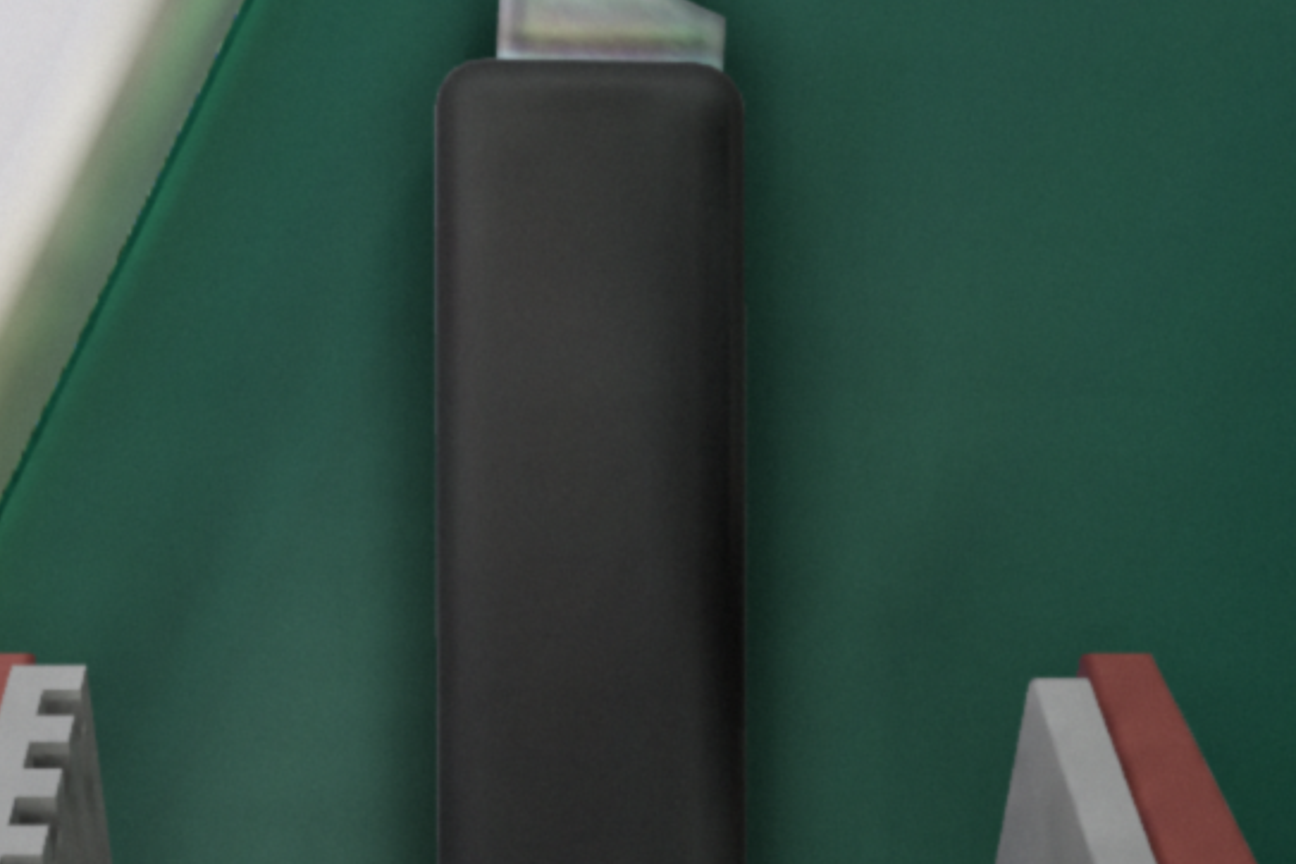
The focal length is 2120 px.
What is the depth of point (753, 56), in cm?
17.0
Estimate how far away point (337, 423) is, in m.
0.169
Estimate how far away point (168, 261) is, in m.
0.170
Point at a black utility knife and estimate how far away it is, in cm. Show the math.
Location: (628, 270)
Edge pixels: (436, 491), (746, 491)
Size in pixels = 746 - 436 = 310 px
Physical size ≈ 2.3 cm
Depth = focal length · physical size / size in pixels = 2120 · 2.3 / 310 = 15.7 cm
